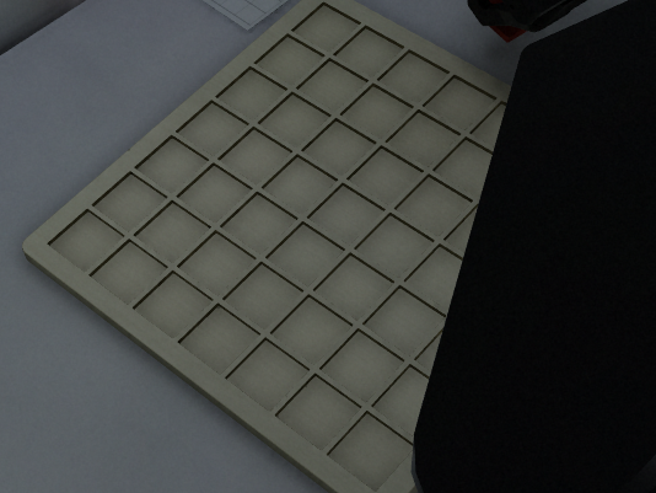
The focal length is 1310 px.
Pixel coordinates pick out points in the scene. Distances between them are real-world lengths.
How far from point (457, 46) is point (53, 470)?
0.995 feet

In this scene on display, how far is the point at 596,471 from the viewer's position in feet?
0.83

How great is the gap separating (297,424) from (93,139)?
7.93 inches

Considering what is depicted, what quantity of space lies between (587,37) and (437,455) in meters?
0.13

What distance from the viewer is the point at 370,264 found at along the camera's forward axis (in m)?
0.60

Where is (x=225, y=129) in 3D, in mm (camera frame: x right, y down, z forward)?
(-52, -59, 659)

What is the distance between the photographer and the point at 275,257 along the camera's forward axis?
611 mm

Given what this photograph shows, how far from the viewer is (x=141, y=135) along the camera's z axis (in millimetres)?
667

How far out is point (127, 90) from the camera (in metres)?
0.69

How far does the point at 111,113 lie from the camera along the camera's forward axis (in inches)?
26.67

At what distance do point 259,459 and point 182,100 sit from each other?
0.21 meters

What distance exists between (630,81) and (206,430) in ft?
0.97

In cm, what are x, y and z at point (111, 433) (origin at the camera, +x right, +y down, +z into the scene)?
(-9.5, 8.2, 56.8)

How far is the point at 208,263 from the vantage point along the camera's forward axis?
0.61 metres

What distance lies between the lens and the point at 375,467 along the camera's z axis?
54.5 cm

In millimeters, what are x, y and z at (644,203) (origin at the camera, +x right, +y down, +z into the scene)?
(71, -10, 295)

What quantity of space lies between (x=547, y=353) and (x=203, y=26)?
0.46 m

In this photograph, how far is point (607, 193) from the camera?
0.31 metres
